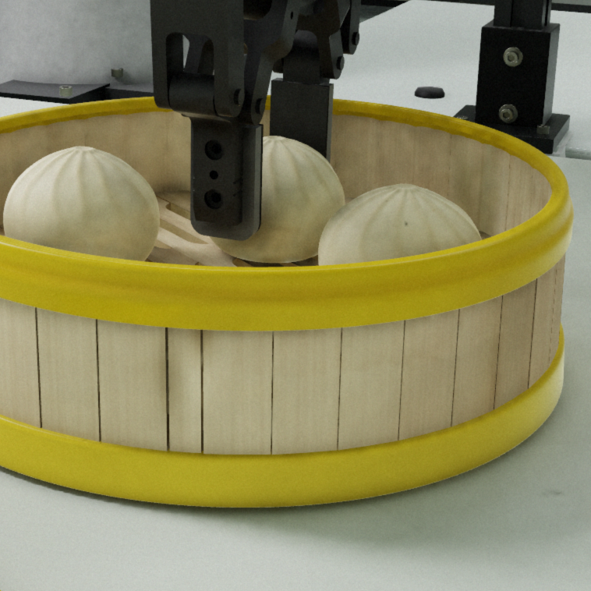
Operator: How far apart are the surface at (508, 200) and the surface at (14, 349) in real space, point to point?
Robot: about 7.9 in
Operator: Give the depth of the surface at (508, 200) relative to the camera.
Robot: about 18.7 in
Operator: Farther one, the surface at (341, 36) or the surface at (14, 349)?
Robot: the surface at (341, 36)
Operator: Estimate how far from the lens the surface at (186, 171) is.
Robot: about 21.1 in
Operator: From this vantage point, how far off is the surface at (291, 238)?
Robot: about 17.5 in
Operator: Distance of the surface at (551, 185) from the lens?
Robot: about 16.5 in
